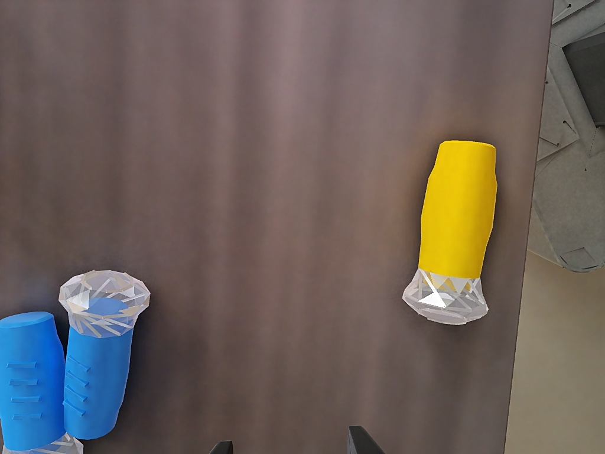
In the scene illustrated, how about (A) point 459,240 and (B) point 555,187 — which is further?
(B) point 555,187

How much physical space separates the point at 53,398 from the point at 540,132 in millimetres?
666

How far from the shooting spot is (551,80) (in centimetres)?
62.9

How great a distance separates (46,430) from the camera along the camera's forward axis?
5.89 inches

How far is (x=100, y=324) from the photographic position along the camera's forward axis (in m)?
0.14

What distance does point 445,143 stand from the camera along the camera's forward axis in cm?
14.1

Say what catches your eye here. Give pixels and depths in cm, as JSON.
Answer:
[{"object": "blue capped tube", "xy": [110, 302], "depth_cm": 13.7}]

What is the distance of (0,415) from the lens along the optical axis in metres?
0.15

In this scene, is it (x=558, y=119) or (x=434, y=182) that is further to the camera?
(x=558, y=119)

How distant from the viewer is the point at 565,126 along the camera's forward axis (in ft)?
2.10

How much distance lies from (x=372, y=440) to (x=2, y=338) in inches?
4.71

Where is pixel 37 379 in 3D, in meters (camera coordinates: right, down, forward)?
(-0.084, 0.048, 0.147)

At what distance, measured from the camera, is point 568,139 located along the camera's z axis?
645mm

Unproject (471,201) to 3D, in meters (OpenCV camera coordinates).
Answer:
(0.050, -0.008, 0.137)

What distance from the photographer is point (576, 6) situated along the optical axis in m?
0.61

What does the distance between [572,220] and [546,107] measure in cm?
16.7
